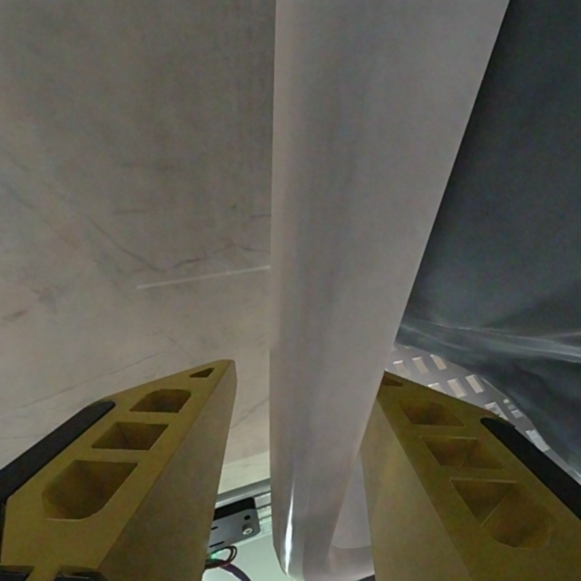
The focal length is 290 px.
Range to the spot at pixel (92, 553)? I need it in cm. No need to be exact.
It's 3 centimetres away.
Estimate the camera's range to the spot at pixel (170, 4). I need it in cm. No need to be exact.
Estimated at 9 centimetres.
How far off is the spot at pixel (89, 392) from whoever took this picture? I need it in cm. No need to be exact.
15 centimetres from the camera.
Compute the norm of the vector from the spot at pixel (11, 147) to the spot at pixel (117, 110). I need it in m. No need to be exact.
0.04 metres
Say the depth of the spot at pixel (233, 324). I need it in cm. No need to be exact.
The camera is 16 centimetres from the spot at pixel (233, 324).
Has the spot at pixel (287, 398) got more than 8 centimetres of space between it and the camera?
no
